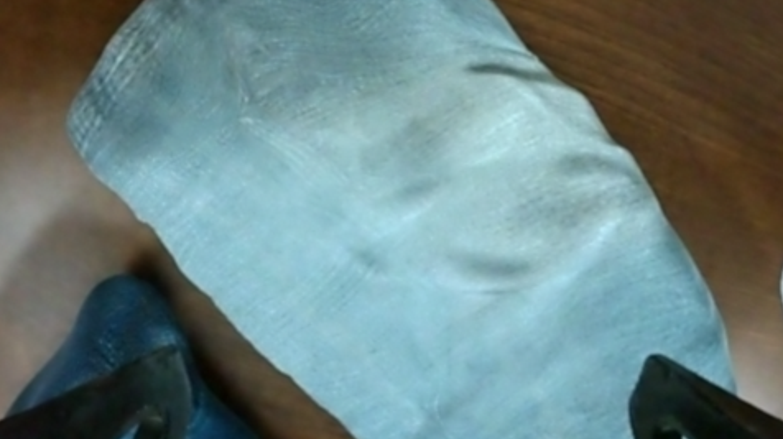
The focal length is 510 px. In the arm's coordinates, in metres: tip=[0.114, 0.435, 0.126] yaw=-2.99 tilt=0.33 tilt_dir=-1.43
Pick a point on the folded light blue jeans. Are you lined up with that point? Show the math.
Folded light blue jeans: pixel (467, 231)
Going straight down, the gripper lands at: (414, 297)
Error right in the picture ≈ 0.015 m
Error up in the picture ≈ 0.022 m
Picture right, in the arm's axes = (cos(yaw), sin(yaw)) = (cos(-2.99), sin(-2.99)) = (-0.989, -0.151)
Picture up, in the arm's axes = (-sin(yaw), cos(yaw)) = (0.151, -0.989)
Move = error right × picture right + error up × picture up = 0.015 × (-0.989, -0.151) + 0.022 × (0.151, -0.989) = (-0.012, -0.024) m
Goal = tip + move = (0.114, 0.435) + (-0.012, -0.024) = (0.102, 0.411) m
Length of the move = √((-0.012)² + (-0.024)²) = 0.027 m
Lined up (within 0.02 m)? 0.027 ≥ 0.02, so no
